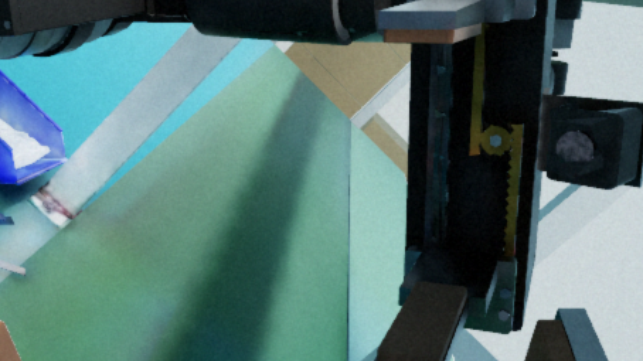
the camera and the surface at 562,2 more than 20 centimetres apart? -> yes
From the camera, how far is the surface at 122,181? -> 79.4 centimetres
How far is the surface at 504,112 away from the surface at 177,94? -> 42.0 centimetres
The surface at 234,41 nearer to the lens than the surface at 232,91? -> yes
Depth estimate for the surface at 255,13, please. -> 46.7 centimetres
Which of the surface at 177,94 and the surface at 504,112 is at the front, depth-wise? -> the surface at 504,112
